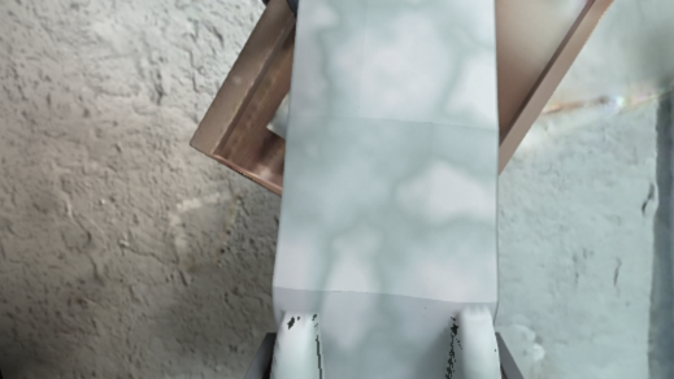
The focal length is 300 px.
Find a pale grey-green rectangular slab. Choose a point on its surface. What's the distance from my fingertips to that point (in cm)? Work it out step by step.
Where the fingertips would meet: pixel (382, 364), depth ≈ 8.2 cm
Pale grey-green rectangular slab: pixel (369, 82), depth ≈ 7.1 cm
Ahead = object depth - fingertip depth = 7.1 - 8.2 = -1.1 cm
Right of the fingertips ≈ -0.3 cm
Down from the fingertips ≈ -7.2 cm
Total distance = √(ahead² + right² + down²) = √((-1.1)² + (-0.3)² + (-7.2)²) = 7.3 cm
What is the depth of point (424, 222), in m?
0.07
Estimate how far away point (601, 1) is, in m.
0.14
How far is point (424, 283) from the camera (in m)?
0.07
